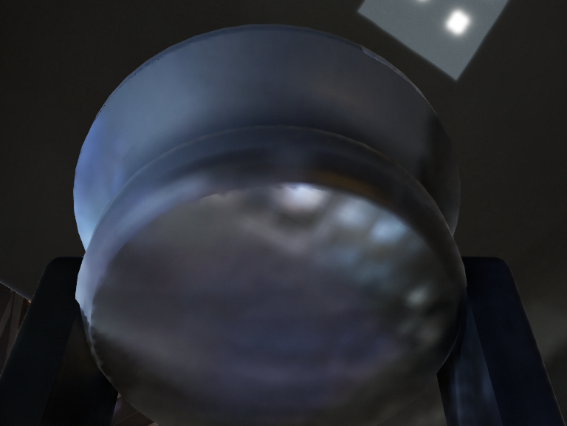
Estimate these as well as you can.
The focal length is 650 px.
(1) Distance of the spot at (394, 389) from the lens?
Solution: Approx. 0.084 m
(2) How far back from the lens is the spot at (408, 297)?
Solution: Approx. 0.075 m
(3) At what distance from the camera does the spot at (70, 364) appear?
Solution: Approx. 0.074 m
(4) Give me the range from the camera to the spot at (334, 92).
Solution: Approx. 0.086 m
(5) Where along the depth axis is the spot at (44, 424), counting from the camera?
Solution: Approx. 0.065 m
